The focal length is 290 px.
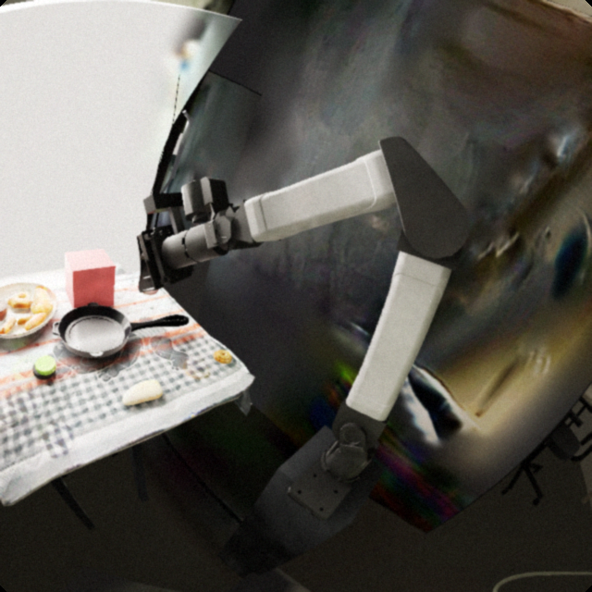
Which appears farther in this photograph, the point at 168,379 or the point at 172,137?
the point at 172,137

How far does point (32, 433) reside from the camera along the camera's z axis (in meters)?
0.24

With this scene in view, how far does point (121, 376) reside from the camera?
1.346 ft

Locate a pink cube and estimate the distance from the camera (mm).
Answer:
[81,280], 466 mm

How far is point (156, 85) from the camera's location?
0.56 m

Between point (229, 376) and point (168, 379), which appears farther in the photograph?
point (229, 376)

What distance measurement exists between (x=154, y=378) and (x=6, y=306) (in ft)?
1.18

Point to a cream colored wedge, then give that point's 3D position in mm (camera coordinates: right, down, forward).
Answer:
(134,397), at (-249, 156, 373)

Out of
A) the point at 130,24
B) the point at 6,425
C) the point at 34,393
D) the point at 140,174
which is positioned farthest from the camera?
the point at 140,174

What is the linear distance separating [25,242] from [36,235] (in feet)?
0.12

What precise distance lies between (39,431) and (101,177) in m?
0.64

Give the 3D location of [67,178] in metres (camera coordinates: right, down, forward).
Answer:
(-0.581, -0.300, 0.520)

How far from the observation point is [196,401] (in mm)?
433

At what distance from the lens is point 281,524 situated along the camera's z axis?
40.5cm

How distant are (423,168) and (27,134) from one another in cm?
79.4

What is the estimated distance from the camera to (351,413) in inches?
12.87

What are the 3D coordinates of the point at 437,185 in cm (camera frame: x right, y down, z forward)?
(12.7, -9.9, 22.0)

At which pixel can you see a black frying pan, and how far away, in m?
[105,324], 0.491 m

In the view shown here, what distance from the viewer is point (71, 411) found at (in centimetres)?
30.7

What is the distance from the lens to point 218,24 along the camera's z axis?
1.808 ft

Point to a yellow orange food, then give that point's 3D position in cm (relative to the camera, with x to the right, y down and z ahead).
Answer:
(40, 298), at (-53.6, 0.5, 42.8)
